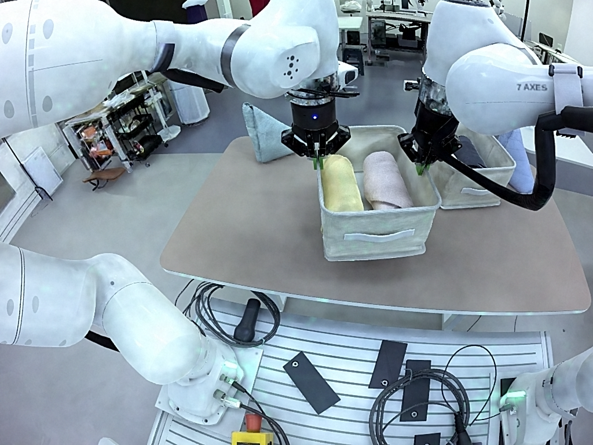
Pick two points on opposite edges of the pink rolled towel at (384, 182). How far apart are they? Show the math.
Physical span ≈ 9.3 cm
Edges: (363, 192), (401, 176)
Apparent span = √((401 - 363)² + (192 - 176)²) = 41 px
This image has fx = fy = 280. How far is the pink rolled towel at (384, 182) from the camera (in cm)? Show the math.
Distance = focal length · physical span / apparent span = 280 · 9.3 / 41 = 63.5 cm
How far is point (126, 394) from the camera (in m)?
1.189
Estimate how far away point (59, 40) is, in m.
0.106
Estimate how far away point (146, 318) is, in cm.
29.7
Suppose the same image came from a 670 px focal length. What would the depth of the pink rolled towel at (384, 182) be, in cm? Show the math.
Distance = focal length · physical span / apparent span = 670 · 9.3 / 41 = 152.0 cm
